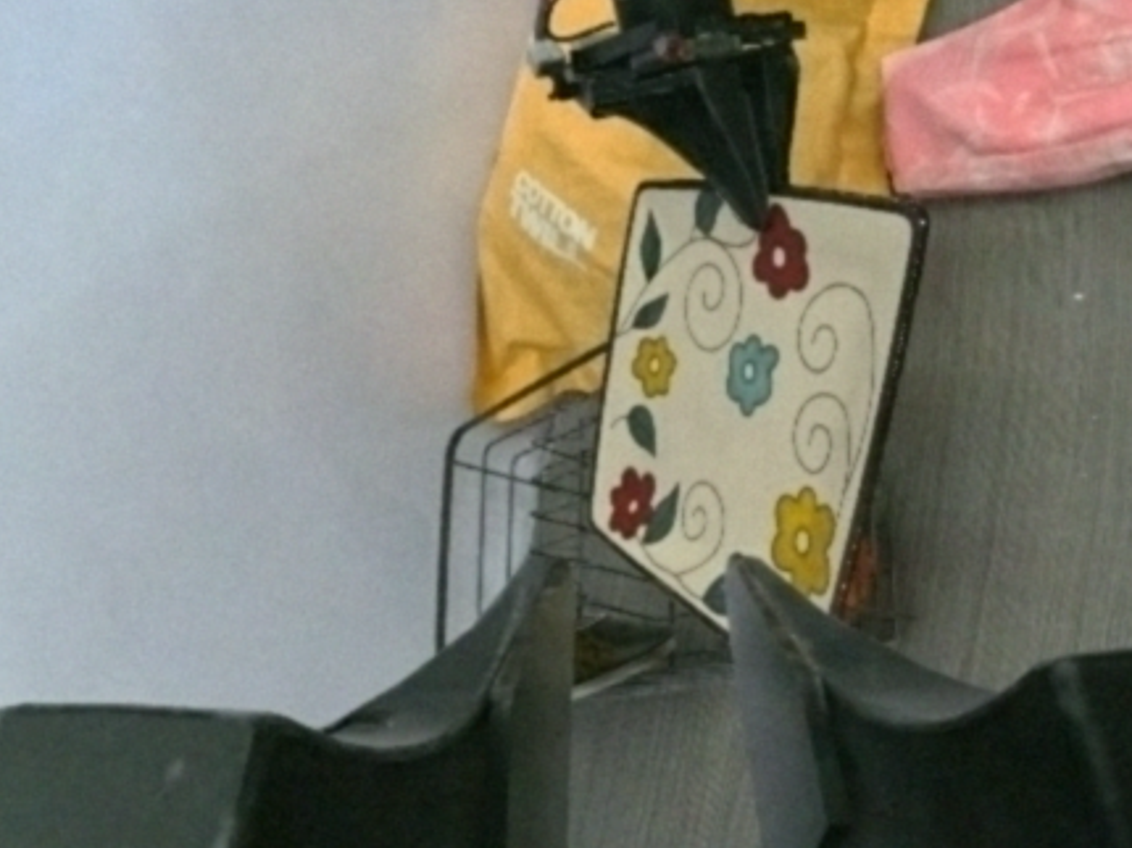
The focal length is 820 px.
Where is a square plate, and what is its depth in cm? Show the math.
Pixel: (783, 417)
Opposite edges: (706, 626), (786, 184)
Size in the image = sqrt((786 - 706)^2 + (626 - 184)^2) = 449 px
Real size: about 21.4 cm
Distance = focal length * real size / size in the image = 820 * 21.4 / 449 = 39.1 cm
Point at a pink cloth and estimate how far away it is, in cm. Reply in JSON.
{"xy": [983, 104], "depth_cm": 47.4}
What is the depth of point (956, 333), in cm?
51.2
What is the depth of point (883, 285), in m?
0.301
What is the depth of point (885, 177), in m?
0.559
